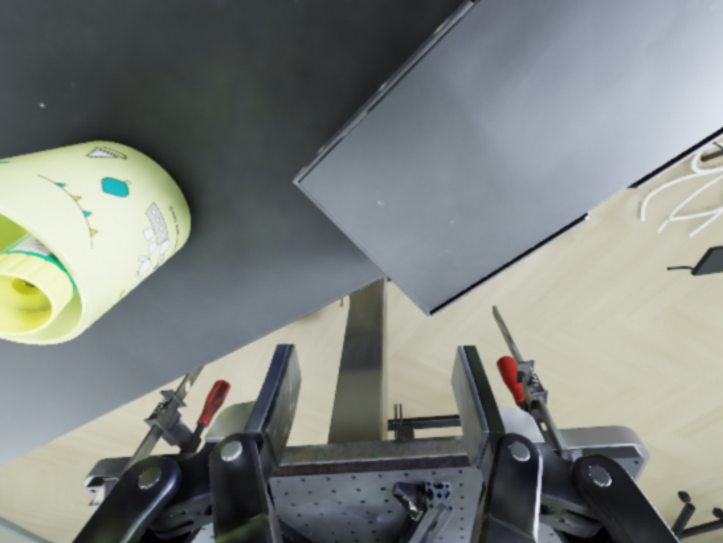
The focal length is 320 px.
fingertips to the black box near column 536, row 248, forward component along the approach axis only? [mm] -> 40 millimeters
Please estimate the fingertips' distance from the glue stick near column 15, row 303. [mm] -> 159 millimeters
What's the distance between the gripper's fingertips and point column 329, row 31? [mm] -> 169 millimeters
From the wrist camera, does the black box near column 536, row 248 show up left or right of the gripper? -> Right
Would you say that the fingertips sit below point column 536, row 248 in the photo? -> Yes
